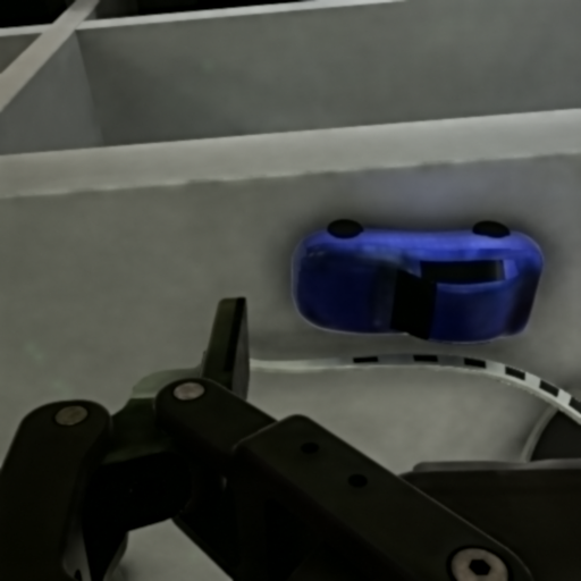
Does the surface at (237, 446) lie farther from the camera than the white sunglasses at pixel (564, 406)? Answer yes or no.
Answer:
no
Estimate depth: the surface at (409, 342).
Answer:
22.1 cm or so.
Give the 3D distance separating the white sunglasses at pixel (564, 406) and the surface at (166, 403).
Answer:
About 13.2 cm.
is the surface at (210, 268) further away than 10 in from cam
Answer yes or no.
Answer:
no
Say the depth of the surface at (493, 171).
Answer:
Roughly 18.6 cm from the viewpoint.
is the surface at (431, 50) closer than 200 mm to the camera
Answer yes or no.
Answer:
no
